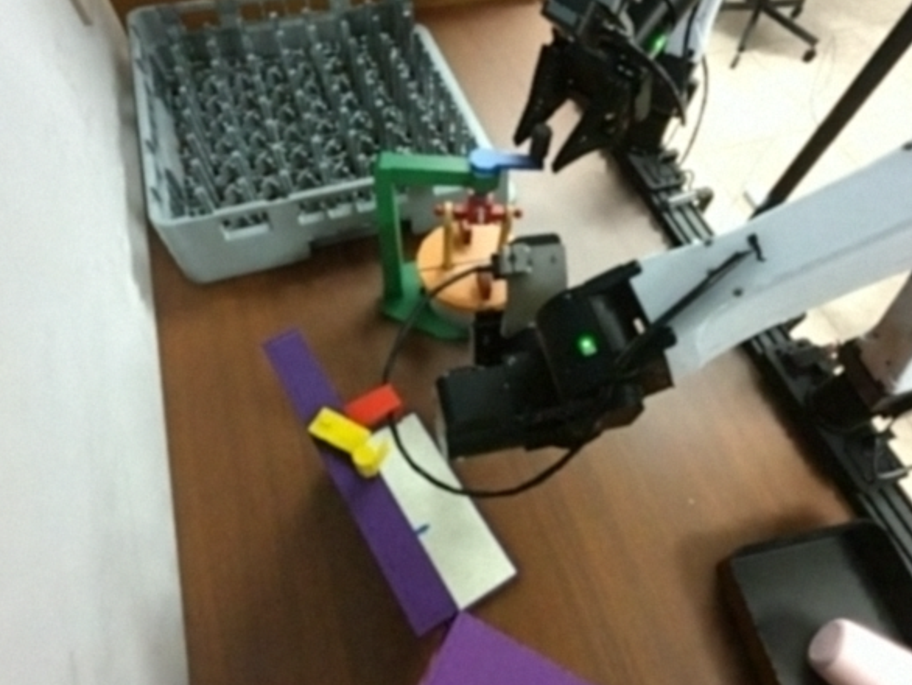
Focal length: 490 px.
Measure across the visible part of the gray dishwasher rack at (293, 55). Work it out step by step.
Actual span ≈ 50.6 cm
Opposite edges: (141, 149), (468, 104)
Span in pixels = √((468 - 141)² + (149 - 104)²) = 330 px
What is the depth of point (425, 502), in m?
0.55
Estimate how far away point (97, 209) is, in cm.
57.4
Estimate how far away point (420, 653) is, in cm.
49.3
